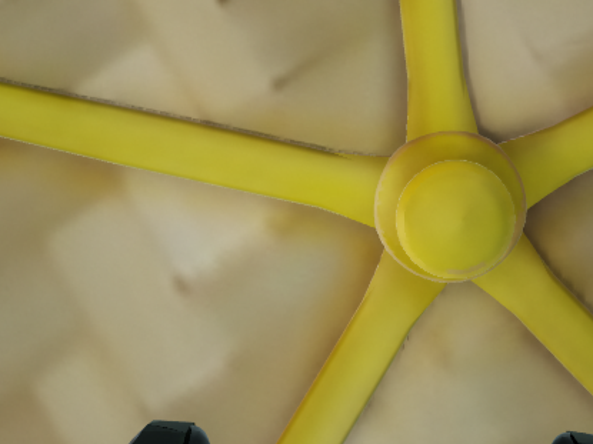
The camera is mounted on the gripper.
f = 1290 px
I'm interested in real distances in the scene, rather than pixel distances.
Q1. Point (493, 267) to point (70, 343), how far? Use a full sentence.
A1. Measured point to point, point (493, 267) and point (70, 343) are 0.057 meters apart.

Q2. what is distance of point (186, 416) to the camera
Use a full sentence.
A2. The distance from the camera to point (186, 416) comes out to 0.171 meters.

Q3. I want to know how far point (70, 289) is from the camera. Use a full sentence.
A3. The distance from the camera to point (70, 289) comes out to 0.171 meters.

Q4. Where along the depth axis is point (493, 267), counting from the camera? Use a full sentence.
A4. In camera coordinates, point (493, 267) has a depth of 0.157 meters.

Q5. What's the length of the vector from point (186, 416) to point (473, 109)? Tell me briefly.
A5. Straight-line distance, point (186, 416) to point (473, 109): 0.055 meters.

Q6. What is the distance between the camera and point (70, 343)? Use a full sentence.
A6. Point (70, 343) lies at roughly 0.172 meters from the camera.

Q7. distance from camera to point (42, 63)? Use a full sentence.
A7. In camera coordinates, point (42, 63) has a depth of 0.168 meters.

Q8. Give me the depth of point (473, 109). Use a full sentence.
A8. From where the picture was taken, point (473, 109) is about 0.157 meters away.

